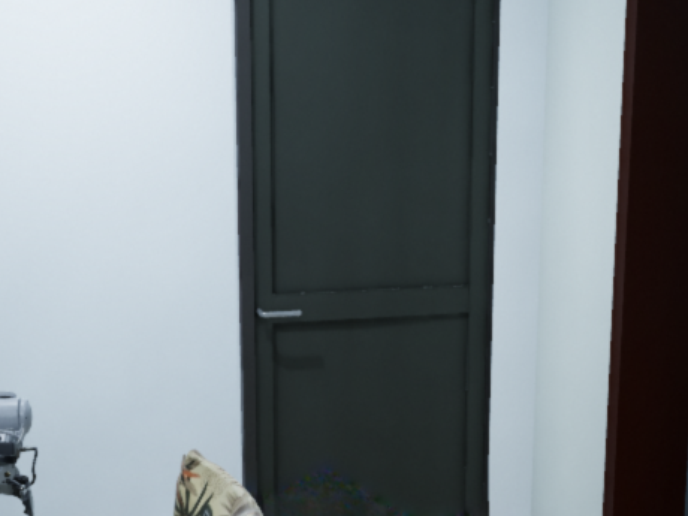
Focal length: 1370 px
Q: Depth order question: does the dark door @ column 247, row 160 come after point column 238, row 509 going away from the camera?
A: yes
Q: Depth of point column 202, row 501 from the viewer in meters? Round it. Answer in a sentence.
A: The distance between the lens and point column 202, row 501 is 2.8 m.
Q: Quick one: depth of point column 275, row 123 in meters? Round it. Answer in a sentence.
A: The camera is separated from point column 275, row 123 by 4.0 m.
Q: Given 2 m, is point column 301, row 235 nearer the camera than that?
A: no
Q: Can you tell how far point column 314, row 193 is from the camera in meters? Round it. Answer in a sentence.
A: The picture puts point column 314, row 193 at a depth of 4.0 m.
Q: Are the camera and point column 329, row 332 separated by more than 2 m?
A: yes
Q: Along the viewing direction, how far away is point column 287, row 247 in meters? Round it. Answer in a sentence.
A: The picture puts point column 287, row 247 at a depth of 4.1 m.
Q: dist point column 301, row 235 to the dark door @ column 247, row 160 in meters? Round it. Answer in a sentence.
A: Point column 301, row 235 and the dark door @ column 247, row 160 sit about 0.3 m from each other.
